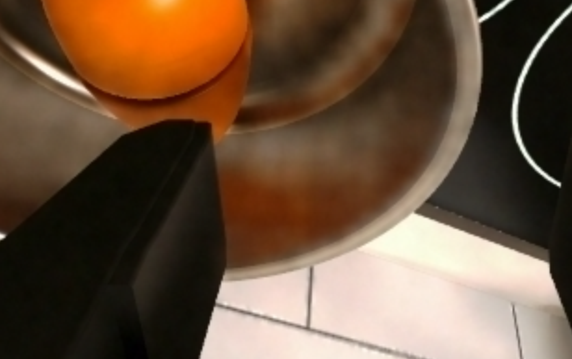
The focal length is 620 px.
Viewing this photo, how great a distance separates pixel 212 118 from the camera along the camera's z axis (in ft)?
0.45

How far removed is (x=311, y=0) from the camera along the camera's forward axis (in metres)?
0.15

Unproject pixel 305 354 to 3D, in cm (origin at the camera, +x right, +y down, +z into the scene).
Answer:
(0.7, 5.6, 21.1)

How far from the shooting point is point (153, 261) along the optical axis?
6.6 centimetres

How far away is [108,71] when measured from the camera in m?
0.12

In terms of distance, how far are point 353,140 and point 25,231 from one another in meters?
0.10

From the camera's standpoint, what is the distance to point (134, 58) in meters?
0.11

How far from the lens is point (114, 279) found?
0.198ft

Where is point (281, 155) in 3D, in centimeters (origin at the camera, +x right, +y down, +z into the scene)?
(-0.1, -0.7, 16.8)

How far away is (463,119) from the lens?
107 millimetres

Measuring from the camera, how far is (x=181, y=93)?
126mm

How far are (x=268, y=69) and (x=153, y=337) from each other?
0.365ft

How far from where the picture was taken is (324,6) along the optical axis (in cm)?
15.0

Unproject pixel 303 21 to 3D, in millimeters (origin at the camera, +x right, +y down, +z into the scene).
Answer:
(5, -40, 154)
